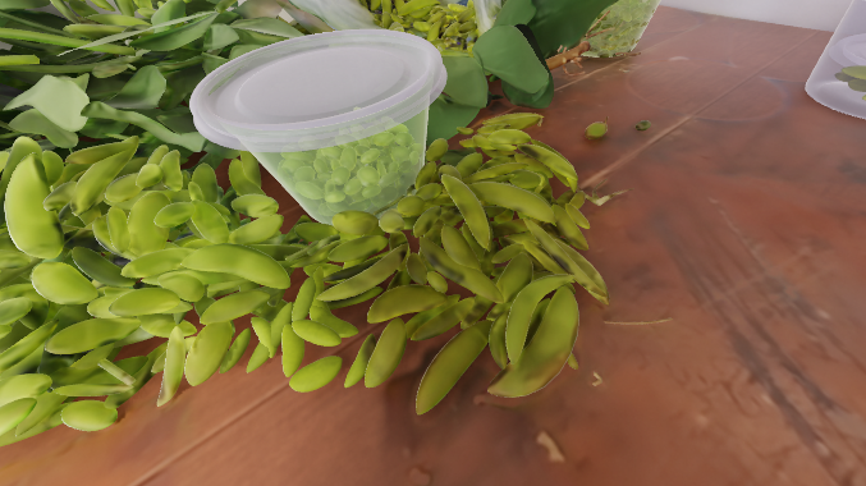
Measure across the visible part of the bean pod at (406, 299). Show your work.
Real span ≈ 3.1 cm
Opposite edges: (369, 309), (441, 291)
Span in the image = √((441 − 369)² + (309 − 291)²) = 74 px
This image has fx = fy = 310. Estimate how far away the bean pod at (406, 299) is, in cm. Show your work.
Depth = focal length × real span ÷ span in the image = 310 × 3.1 ÷ 74 = 13.0 cm
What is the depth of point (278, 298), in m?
0.14
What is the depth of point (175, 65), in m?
0.17
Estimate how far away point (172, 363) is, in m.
0.12
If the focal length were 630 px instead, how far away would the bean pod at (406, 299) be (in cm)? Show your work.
Depth = focal length × real span ÷ span in the image = 630 × 3.1 ÷ 74 = 26.4 cm
